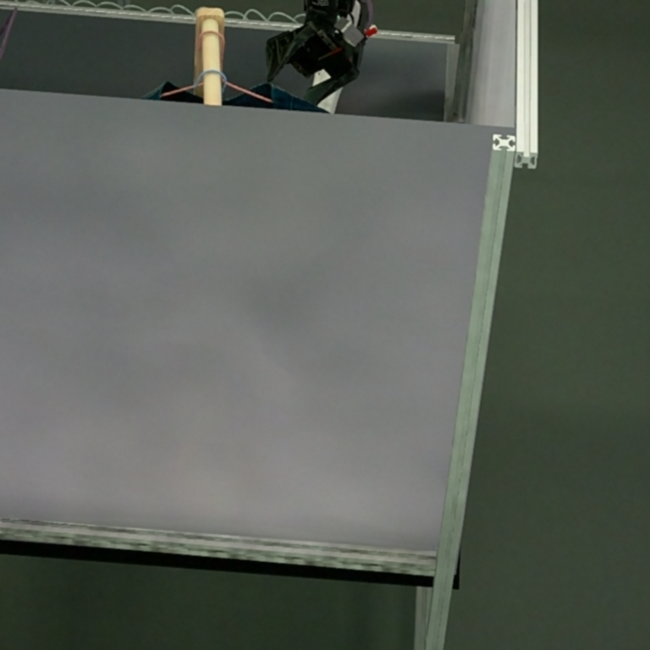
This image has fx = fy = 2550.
How far away from the viewer does the spot at (224, 542) sit?
The depth is 13.9 feet.

Where along the depth axis is the spot at (143, 39), counting from the camera?
About 16.6 feet.

Depth to the spot at (621, 586), please.
About 17.0 feet from the camera.

is the spot at (249, 553) closer than 30 feet to the camera
Yep.

